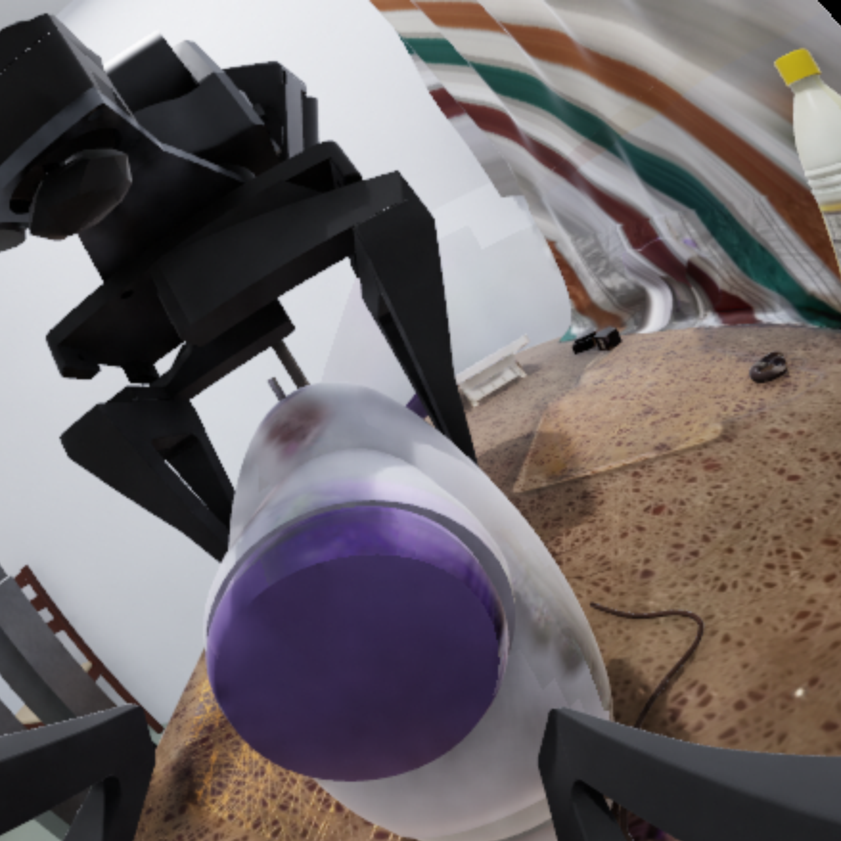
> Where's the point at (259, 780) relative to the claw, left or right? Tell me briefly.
My answer: left.
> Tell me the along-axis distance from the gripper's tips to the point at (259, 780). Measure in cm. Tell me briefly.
About 15 centimeters.
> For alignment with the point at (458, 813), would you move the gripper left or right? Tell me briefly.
Easy: right.
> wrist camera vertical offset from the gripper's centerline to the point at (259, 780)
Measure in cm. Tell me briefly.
17 centimeters down.
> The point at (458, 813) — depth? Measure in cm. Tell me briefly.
Close to 8 centimeters.
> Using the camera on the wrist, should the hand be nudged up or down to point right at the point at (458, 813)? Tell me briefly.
Down, toward the point at (458, 813).
